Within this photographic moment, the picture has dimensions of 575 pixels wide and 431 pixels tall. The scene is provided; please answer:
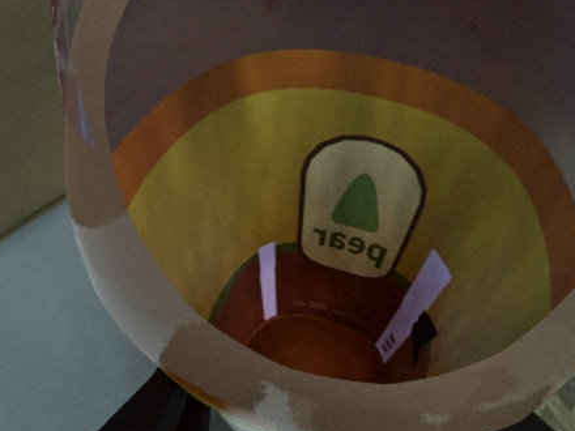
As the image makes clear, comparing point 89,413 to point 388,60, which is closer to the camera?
point 388,60

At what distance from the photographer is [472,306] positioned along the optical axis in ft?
0.234

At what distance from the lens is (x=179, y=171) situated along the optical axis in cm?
6.6

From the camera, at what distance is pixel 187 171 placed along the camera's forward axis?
0.069m

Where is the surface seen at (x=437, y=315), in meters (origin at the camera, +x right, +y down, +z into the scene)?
(0.044, 0.028, 0.093)

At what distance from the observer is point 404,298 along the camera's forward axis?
11.3 centimetres

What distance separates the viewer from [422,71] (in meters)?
0.065

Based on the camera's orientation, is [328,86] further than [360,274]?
No

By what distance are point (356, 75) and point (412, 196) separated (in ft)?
0.115

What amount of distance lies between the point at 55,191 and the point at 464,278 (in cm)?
28.3

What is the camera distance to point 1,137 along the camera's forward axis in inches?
6.91

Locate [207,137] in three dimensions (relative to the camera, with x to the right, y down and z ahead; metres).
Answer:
(-0.017, -0.016, 0.071)

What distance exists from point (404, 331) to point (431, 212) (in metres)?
0.056

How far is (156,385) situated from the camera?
0.071 m

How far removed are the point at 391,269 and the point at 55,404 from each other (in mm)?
196

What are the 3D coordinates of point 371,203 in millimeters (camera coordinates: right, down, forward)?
(24, -4, 96)

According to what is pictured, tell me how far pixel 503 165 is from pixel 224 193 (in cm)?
6.3

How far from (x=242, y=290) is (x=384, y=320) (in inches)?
2.30

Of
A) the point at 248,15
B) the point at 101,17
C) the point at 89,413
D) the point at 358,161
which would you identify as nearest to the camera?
the point at 101,17

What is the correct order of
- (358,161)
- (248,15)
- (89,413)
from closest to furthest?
(248,15)
(358,161)
(89,413)

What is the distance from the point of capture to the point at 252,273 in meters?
0.120

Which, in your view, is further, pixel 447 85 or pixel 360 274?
pixel 360 274

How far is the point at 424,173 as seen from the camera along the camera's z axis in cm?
8.1
